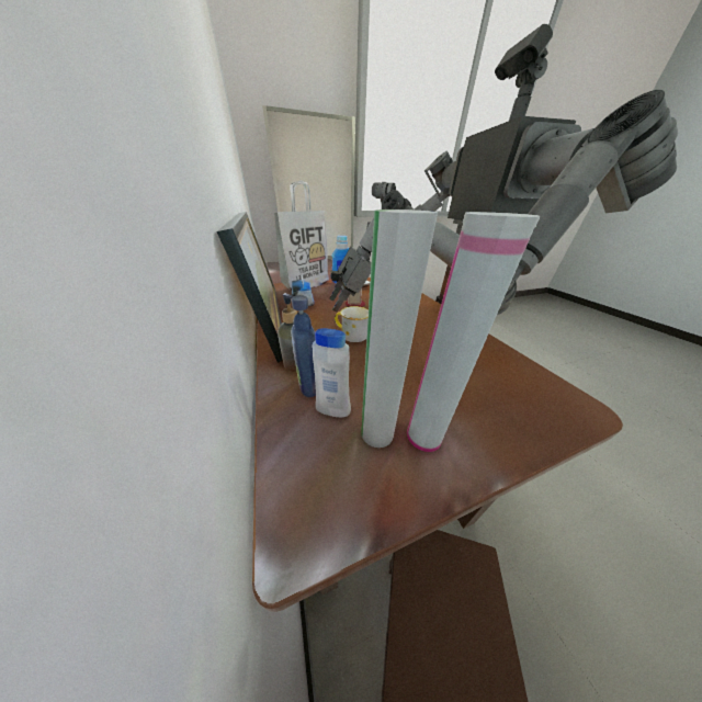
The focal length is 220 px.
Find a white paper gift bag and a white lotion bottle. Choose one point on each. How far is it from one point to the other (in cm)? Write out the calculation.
White paper gift bag: pixel (303, 258), depth ≈ 105.9 cm
White lotion bottle: pixel (338, 368), depth ≈ 40.4 cm
Gap across the image ≈ 51.7 cm
Depth gap = 105.9 − 40.4 = 65.5 cm
Straight-line distance = √(gap across the image² + depth gap²) = √(51.7² + 65.5²) = 83.4 cm
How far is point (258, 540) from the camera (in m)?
0.310
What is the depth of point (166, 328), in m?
0.192
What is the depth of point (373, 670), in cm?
64.8
